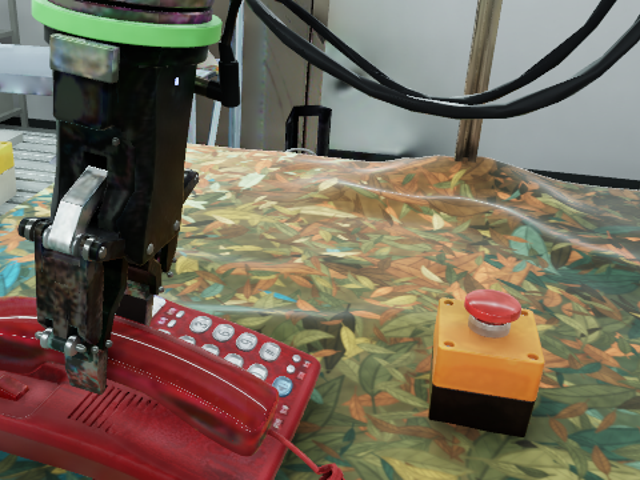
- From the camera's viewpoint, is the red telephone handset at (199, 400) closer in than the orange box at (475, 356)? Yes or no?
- Yes
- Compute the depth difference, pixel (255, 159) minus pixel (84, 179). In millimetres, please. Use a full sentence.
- Behind pixel (84, 179), at a greater camera distance, sits pixel (255, 159), by 732 millimeters.
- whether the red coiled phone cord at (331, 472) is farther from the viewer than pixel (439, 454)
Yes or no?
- No
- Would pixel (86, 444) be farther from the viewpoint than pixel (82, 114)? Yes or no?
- Yes
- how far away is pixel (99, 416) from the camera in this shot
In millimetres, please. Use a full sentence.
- Judging by eye, pixel (99, 416) is 410 millimeters from the camera.
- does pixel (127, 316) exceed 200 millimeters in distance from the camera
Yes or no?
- Yes
